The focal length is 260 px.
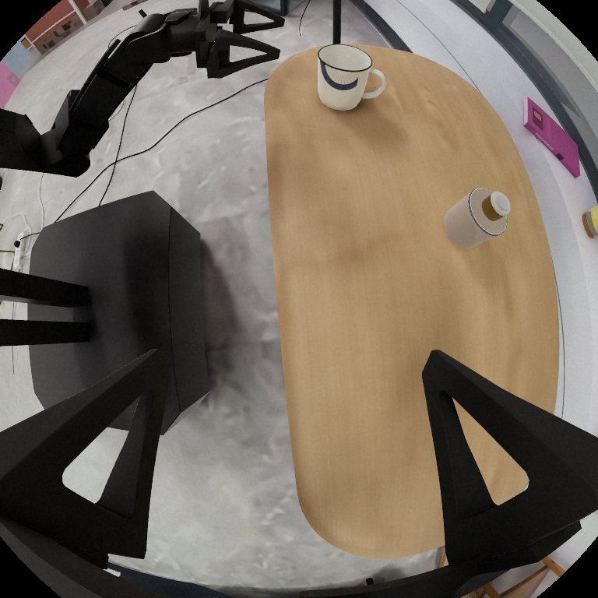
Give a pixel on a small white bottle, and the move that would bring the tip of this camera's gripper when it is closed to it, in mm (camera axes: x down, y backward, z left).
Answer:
(469, 216), offset (-128, -180, -215)

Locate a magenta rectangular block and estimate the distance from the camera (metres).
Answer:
(550, 138), 0.403 metres

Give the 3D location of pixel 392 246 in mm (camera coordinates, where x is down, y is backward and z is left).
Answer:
(-71, -335, -127)

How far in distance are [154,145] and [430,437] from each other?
124.5 centimetres

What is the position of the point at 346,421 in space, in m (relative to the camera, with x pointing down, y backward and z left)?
(0.160, -0.314, -0.063)

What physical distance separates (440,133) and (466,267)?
248 mm

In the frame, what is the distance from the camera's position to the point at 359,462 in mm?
309

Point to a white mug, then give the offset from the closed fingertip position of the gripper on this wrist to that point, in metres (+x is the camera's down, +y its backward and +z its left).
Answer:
[346,80], offset (-0.335, -0.190, -0.068)

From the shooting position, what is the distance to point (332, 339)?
32.4 cm

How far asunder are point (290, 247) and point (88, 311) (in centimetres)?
58.1

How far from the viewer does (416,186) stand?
0.344 m

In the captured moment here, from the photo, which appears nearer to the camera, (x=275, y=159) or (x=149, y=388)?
(x=149, y=388)

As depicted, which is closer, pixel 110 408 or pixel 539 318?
pixel 110 408

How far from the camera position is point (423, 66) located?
14.74 inches

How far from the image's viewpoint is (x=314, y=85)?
0.362 m

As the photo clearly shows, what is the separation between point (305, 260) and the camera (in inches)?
13.11

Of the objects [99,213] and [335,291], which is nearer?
[335,291]

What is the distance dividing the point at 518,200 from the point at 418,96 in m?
0.273

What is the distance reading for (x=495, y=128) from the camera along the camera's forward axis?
36.1 centimetres

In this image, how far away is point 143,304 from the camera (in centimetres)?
53.3
